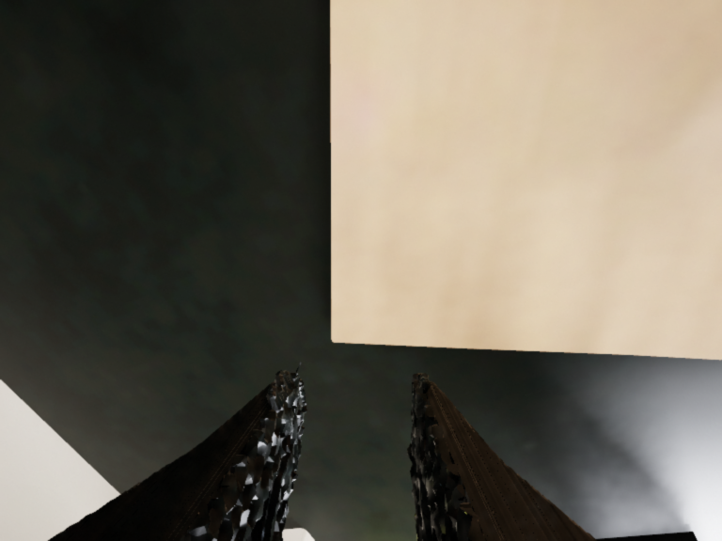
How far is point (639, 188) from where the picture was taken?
9.5 cm.
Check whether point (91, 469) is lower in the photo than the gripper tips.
Yes.
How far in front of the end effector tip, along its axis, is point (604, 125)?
2.3 cm.
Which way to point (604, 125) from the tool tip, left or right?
Right.
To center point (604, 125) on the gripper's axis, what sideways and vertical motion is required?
Right by 5.2 cm, up by 5.7 cm.
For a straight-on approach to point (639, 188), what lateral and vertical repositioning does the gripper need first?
Right by 6.3 cm, up by 4.4 cm.
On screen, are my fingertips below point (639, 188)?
Yes.
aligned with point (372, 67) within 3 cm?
No.
